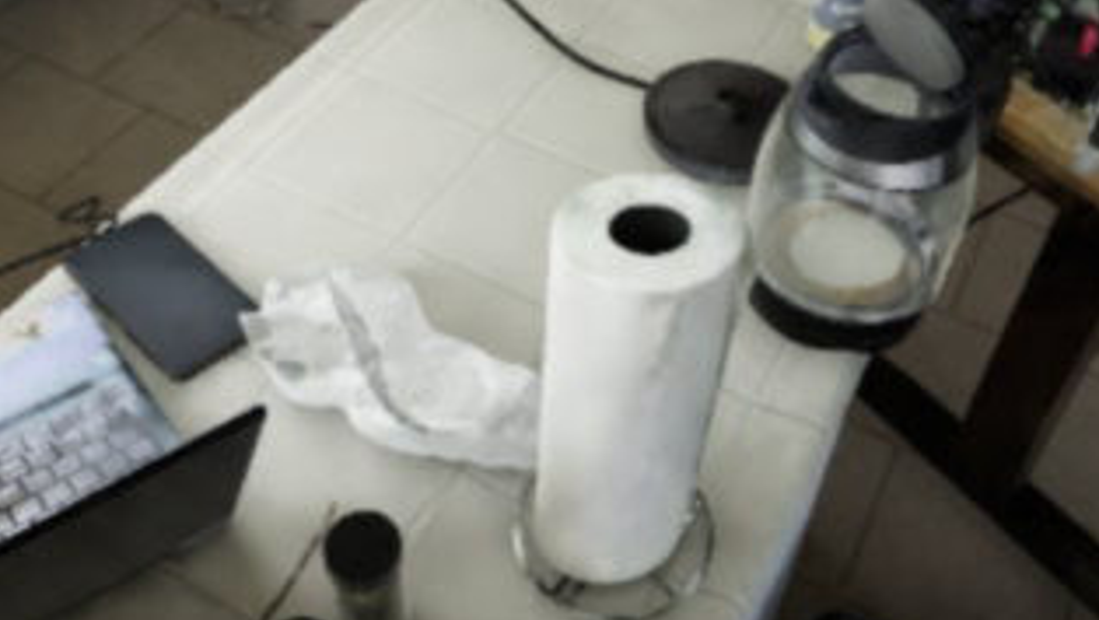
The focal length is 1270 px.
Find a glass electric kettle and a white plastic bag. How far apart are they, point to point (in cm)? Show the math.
Glass electric kettle: at (841, 134), depth ≈ 83.6 cm
White plastic bag: at (435, 390), depth ≈ 84.1 cm
Gap across the image ≈ 31.8 cm
Depth gap = 84.1 − 83.6 = 0.5 cm
Total distance = √(gap across the image² + depth gap²) = √(31.8² + 0.5²) = 31.8 cm
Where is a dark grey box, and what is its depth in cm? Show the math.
Position in the image: (141, 274)
Edges: (123, 332), (202, 252)
Size in pixels = √((202 − 123)² + (332 − 252)²) = 112 px
True size ≈ 8.6 cm
Distance = focal length × true size ÷ size in pixels = 1270 × 8.6 ÷ 112 = 97.5 cm
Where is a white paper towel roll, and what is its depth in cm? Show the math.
Position in the image: (649, 369)
Edges: (542, 373), (720, 383)
Size in pixels = √((720 − 542)² + (383 − 373)²) = 178 px
True size ≈ 9.9 cm
Distance = focal length × true size ÷ size in pixels = 1270 × 9.9 ÷ 178 = 70.6 cm
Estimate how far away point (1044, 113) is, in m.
1.49
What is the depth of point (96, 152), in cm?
237.5
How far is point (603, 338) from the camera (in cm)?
63.3
